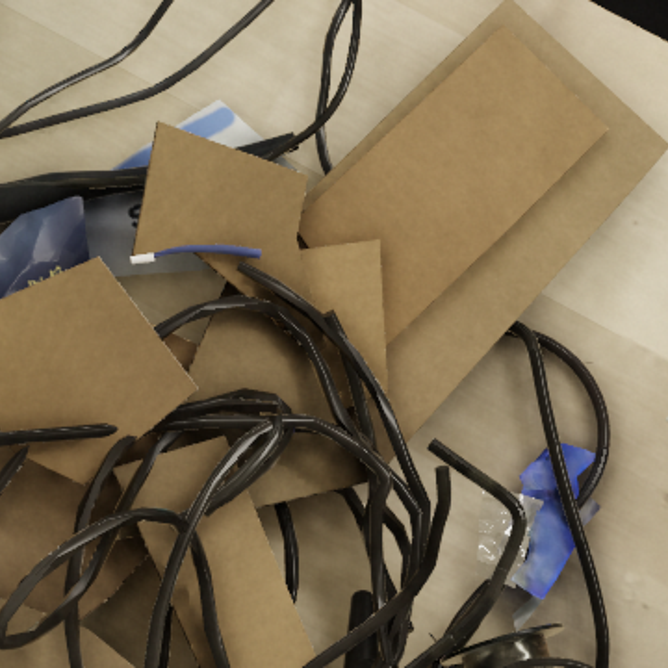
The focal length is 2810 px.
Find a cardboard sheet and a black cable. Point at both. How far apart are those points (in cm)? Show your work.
Cardboard sheet: pixel (494, 101), depth: about 125.4 cm
Black cable: pixel (550, 433), depth: about 123.0 cm
Difference across the image: about 14.9 cm
Depth difference = 125.4 - 123.0 = 2.4 cm
Straight-line distance = sqrt(difference across the image^2 + depth difference^2) = sqrt(14.9^2 + 2.4^2) = 15.1 cm
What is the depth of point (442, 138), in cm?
124.6
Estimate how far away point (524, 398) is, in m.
1.257
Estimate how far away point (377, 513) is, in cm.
119.0
